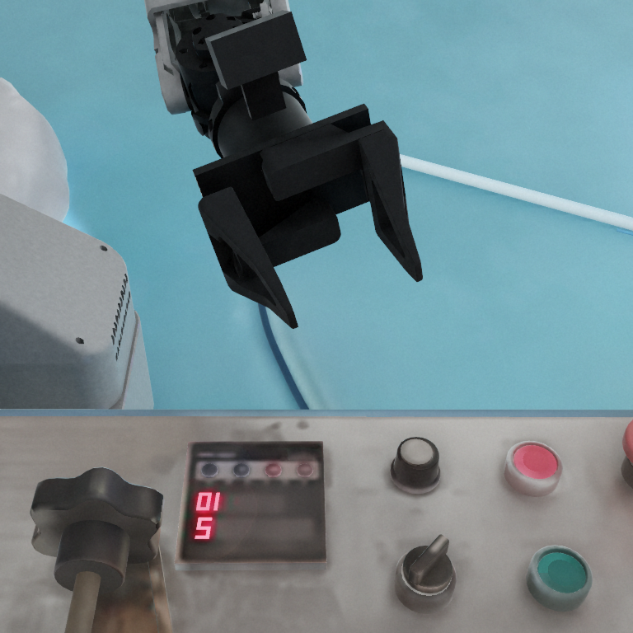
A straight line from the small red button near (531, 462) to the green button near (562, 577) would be 6.8 centimetres long.
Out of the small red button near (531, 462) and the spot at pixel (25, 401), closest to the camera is the small red button near (531, 462).
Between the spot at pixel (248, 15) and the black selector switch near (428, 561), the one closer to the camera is the black selector switch near (428, 561).
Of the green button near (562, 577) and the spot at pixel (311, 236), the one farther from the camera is the spot at pixel (311, 236).
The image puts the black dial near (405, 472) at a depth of 46.1 centimetres.
